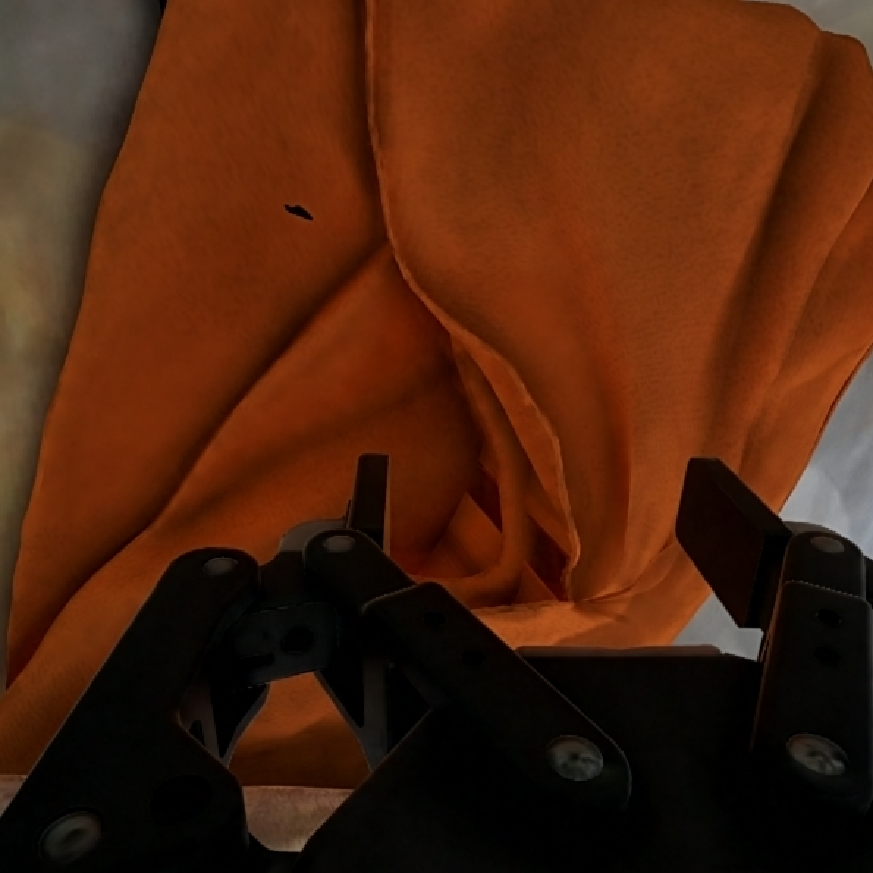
Can you confirm point column 822, row 122 lies to the right of the end effector? Return JSON.
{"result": true}
I want to know the distance between the gripper fingertips and point column 590, row 583. Answer in mm. Return JSON.
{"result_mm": 54}
If we only count the gripper's forward direction, how far is point column 121, row 316 from the fingertips in mm? Return JSON.
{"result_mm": 68}
Gripper needs to face point column 121, row 316. What's the shift across and up/down in mm? Return JSON. Use signs: + is right and up.
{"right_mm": -119, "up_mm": 26}
Distance from the jaw tips to point column 822, row 122 along the approach axis in mm? Return JSON.
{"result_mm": 76}
